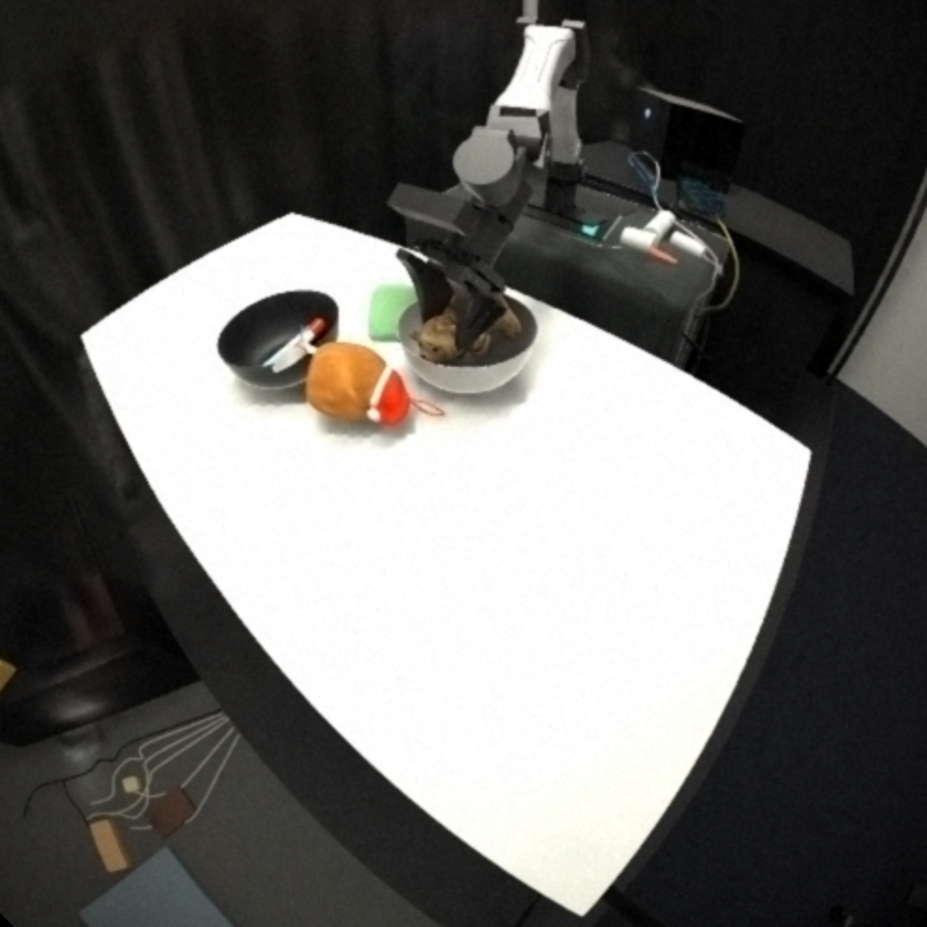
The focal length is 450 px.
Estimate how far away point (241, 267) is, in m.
0.792
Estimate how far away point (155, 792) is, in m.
0.746
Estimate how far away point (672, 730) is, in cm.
30.8
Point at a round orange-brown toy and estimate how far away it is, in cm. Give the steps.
Position in the image: (377, 388)
Edges: (308, 368), (445, 412)
Size in pixels = √((445 - 308)² + (412 - 368)²) = 144 px
Actual size ≈ 16.3 cm
Depth = focal length · actual size / size in pixels = 450 · 16.3 / 144 = 50.9 cm
